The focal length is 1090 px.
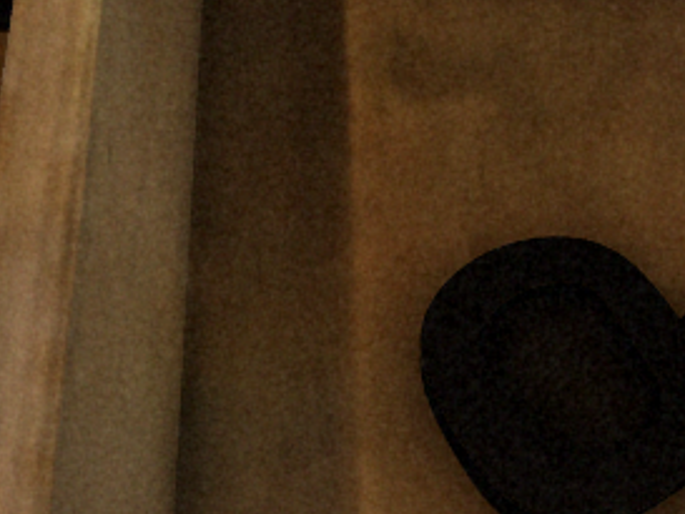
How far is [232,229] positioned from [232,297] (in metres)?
0.017

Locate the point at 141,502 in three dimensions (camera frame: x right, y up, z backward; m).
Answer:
(-0.035, -0.043, -0.190)

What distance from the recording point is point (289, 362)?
0.237 metres

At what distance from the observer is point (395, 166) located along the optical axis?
0.262 metres

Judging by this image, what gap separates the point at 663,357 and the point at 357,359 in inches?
2.58

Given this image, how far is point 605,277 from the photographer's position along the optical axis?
0.228 m

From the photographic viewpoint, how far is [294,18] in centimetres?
28.5

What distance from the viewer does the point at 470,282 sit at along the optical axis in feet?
0.751

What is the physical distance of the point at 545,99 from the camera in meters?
0.272

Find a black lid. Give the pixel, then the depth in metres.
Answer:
(543, 374), 0.221 metres

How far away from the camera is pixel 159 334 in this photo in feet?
0.698

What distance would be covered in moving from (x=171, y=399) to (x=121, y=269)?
49mm

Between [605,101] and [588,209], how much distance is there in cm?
3.2

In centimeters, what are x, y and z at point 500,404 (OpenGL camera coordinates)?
(3.1, -2.9, -21.5)

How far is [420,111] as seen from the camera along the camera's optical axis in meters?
0.270
